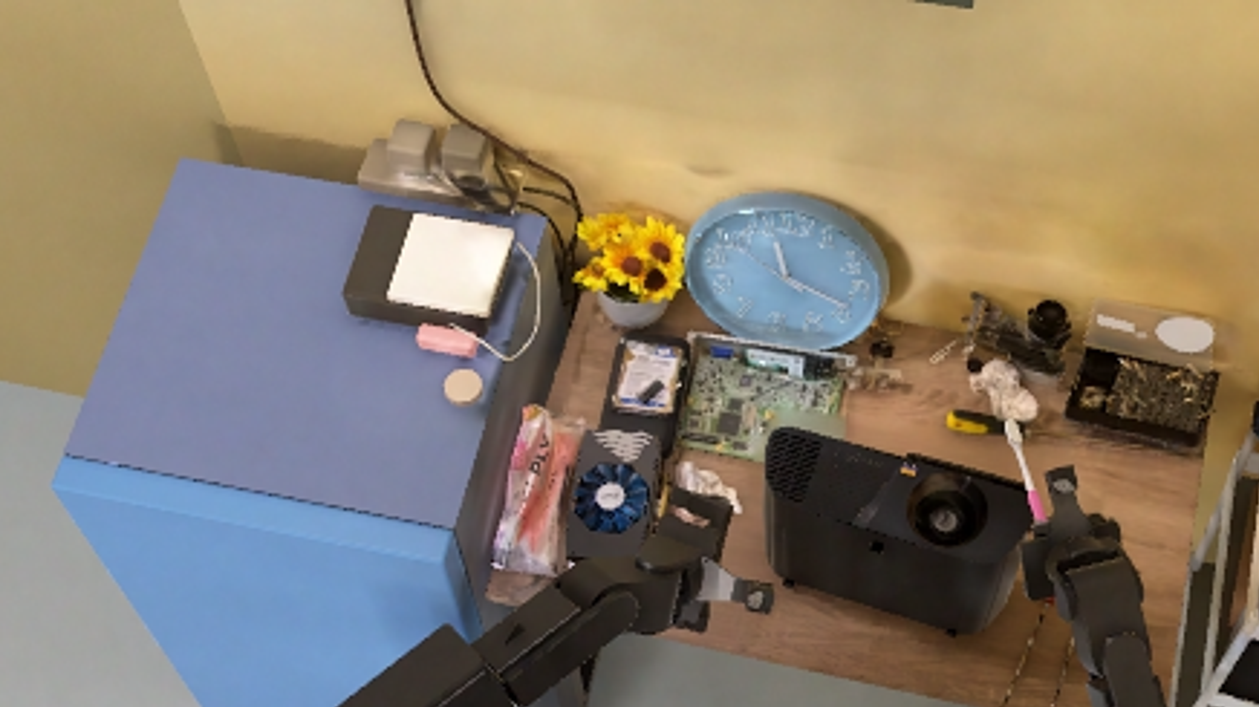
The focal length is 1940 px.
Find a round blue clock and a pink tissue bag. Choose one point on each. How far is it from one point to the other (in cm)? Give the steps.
Round blue clock: at (792, 269), depth ≈ 235.6 cm
Pink tissue bag: at (521, 529), depth ≈ 232.6 cm
Gap across the image ≈ 45.5 cm
Depth gap = 235.6 - 232.6 = 3.0 cm
Total distance = √(gap across the image² + depth gap²) = √(45.5² + 3.0²) = 45.6 cm
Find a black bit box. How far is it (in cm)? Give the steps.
Location: (1156, 339)
Edges: (1132, 435), (1160, 309)
Size in the image = √((1160 - 1132)² + (435 - 309)²) = 129 px
Real size ≈ 15.9 cm
Depth = focal length · real size / size in the image = 1940 · 15.9 / 129 = 239.1 cm
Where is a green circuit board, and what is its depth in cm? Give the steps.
Location: (812, 396)
Edges: (690, 391), (845, 415)
Size in the image = √((845 - 690)² + (415 - 391)²) = 157 px
Real size ≈ 19.7 cm
Depth = focal length · real size / size in the image = 1940 · 19.7 / 157 = 243.4 cm
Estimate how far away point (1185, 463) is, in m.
2.37
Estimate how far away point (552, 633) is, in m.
1.84
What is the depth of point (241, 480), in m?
2.24
